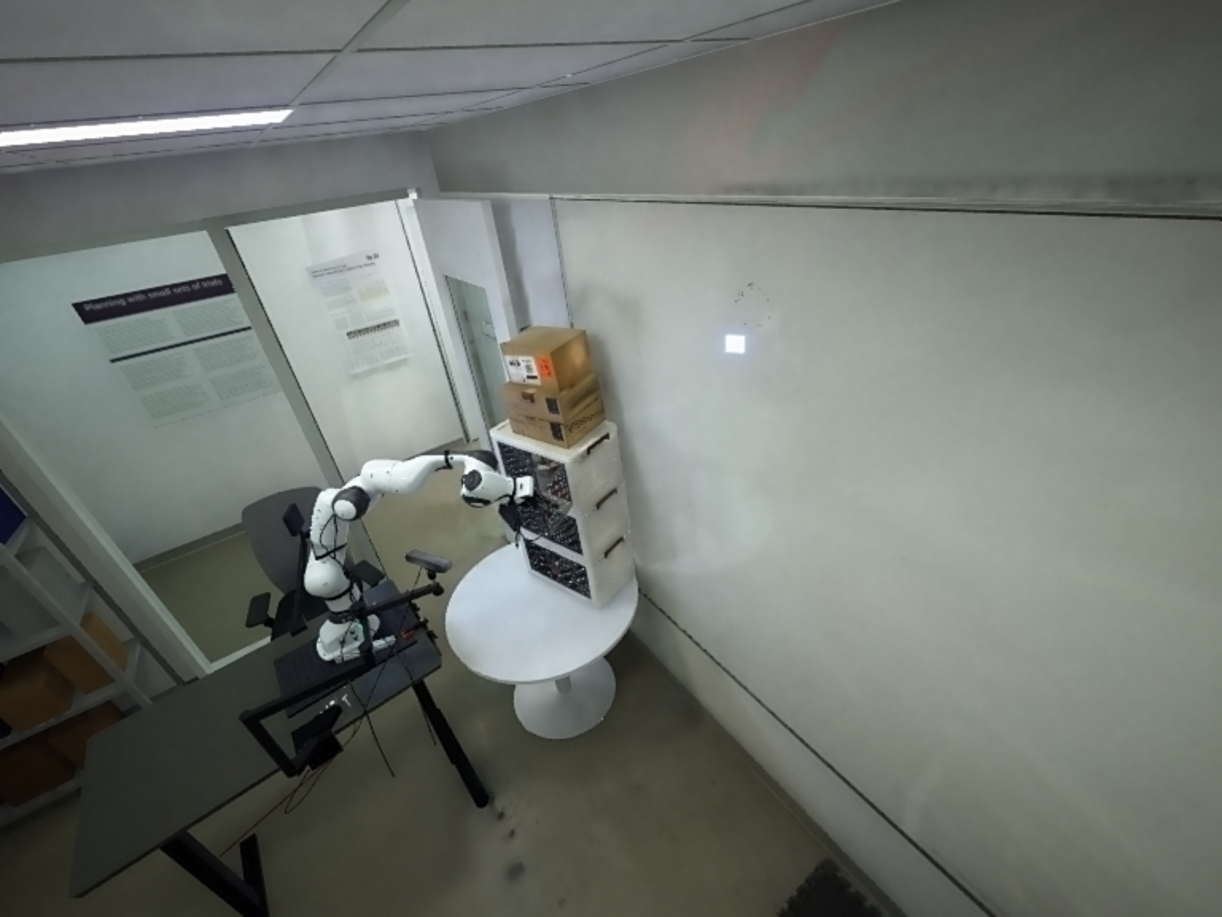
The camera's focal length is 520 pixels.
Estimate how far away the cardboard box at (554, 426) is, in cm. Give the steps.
Actual span ≈ 37.8 cm
Edge pixels: (515, 433), (605, 418)
Apparent span = √((605 − 515)² + (433 − 418)²) = 91 px
Depth = focal length × actual span / apparent span = 520 × 37.8 / 91 = 216.0 cm
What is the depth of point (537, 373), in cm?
195.0
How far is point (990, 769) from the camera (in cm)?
128.2
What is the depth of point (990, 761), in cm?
127.3
